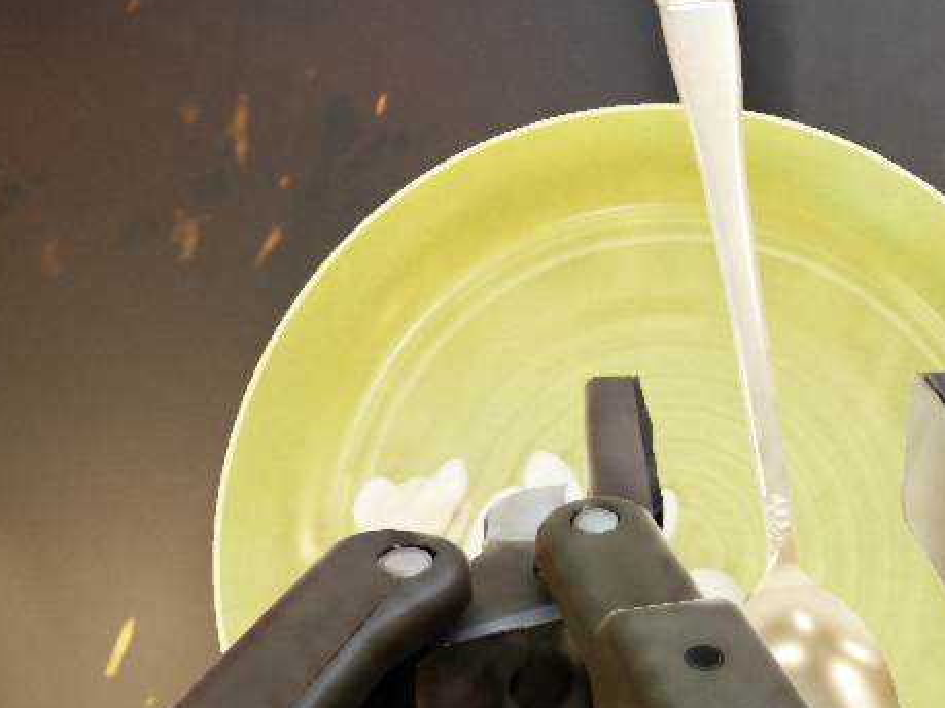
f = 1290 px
measured fingertip distance to the silver spoon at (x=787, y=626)	0.107 metres
gripper aim correction toward the spot at (x=60, y=145)	Left 0.139 metres; up 0.009 metres
the spot at (x=60, y=145) forward separation from the gripper tips along the gripper's axis	0.150 metres
